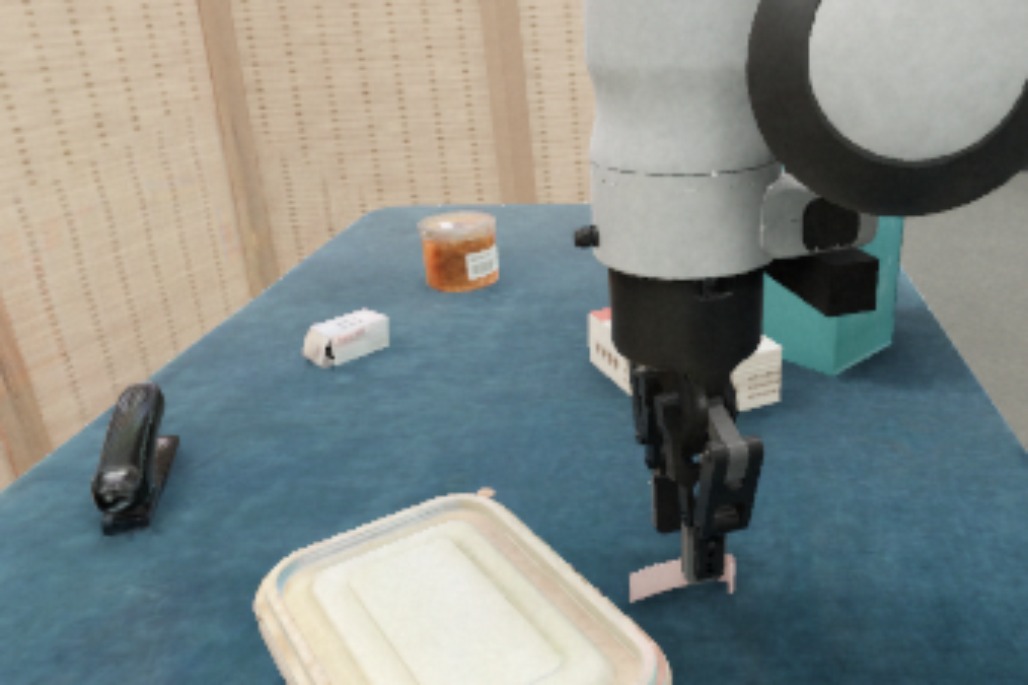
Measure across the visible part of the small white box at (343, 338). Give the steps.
Actual size ≈ 7.8 cm
Edges: (304, 352), (389, 324)
Apparent size = √((389 − 304)² + (352 − 324)²) = 89 px
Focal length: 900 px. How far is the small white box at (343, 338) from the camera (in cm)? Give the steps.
Distance from the camera = focal length × actual size / apparent size = 900 × 7.8 / 89 = 78.9 cm
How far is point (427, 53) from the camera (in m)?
1.570
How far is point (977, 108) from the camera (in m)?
0.260
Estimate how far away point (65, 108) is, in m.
1.272
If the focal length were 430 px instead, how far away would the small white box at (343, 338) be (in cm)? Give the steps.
Distance from the camera = focal length × actual size / apparent size = 430 × 7.8 / 89 = 37.7 cm
